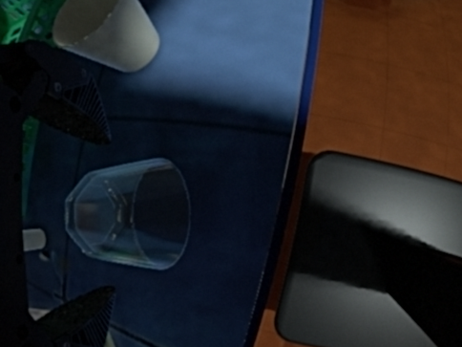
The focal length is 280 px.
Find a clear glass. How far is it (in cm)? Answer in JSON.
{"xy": [121, 206], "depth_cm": 15.2}
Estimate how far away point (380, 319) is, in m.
0.678
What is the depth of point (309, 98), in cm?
19.1
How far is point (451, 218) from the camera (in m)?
0.617
